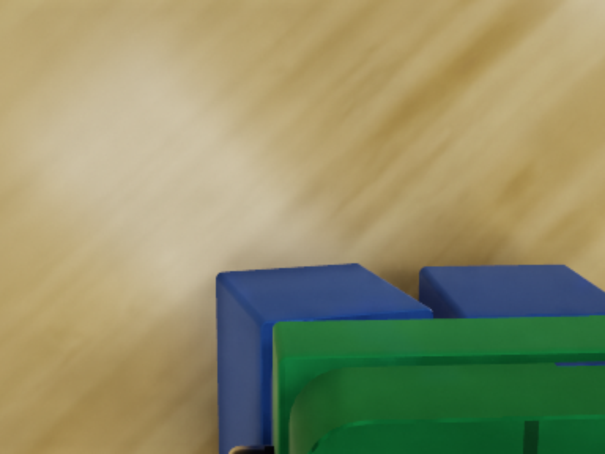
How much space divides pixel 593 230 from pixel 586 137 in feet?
0.070

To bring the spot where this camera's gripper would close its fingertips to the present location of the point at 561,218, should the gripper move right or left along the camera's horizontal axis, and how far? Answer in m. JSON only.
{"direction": "right", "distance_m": 0.031}

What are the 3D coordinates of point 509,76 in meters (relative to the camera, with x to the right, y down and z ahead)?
(0.044, -0.032, 0.208)

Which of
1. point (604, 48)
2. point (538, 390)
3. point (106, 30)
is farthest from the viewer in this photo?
point (604, 48)

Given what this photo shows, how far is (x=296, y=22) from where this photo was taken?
0.629ft

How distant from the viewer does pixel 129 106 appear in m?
0.185

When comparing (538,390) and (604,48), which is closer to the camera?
(538,390)

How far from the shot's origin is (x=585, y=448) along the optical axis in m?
0.125

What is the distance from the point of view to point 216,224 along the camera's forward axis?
19.4 cm

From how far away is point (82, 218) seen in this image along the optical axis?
0.611ft

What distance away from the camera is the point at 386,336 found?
0.499 ft

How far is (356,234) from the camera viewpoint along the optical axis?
0.203 m

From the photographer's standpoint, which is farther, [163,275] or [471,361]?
[163,275]

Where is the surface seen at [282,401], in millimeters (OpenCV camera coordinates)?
(-3, 26, 143)

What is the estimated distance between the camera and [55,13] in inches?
7.01

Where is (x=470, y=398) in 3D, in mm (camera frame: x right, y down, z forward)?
(23, 23, 131)

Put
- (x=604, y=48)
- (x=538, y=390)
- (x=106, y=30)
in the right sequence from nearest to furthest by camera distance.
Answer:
(x=538, y=390)
(x=106, y=30)
(x=604, y=48)

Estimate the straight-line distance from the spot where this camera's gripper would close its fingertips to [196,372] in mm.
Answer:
59

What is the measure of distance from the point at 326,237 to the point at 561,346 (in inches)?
2.59

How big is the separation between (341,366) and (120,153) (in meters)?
0.069

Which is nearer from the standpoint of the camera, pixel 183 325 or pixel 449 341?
pixel 449 341

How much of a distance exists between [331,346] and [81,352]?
2.55 inches

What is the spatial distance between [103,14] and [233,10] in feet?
0.082

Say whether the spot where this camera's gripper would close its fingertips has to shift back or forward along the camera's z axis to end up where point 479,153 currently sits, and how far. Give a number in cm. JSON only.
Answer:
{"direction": "forward", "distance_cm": 4.0}

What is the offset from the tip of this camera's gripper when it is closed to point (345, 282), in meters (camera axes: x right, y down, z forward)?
(-0.018, -0.035, 0.018)

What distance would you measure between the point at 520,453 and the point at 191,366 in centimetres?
8.9

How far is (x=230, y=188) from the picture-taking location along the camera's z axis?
0.194m
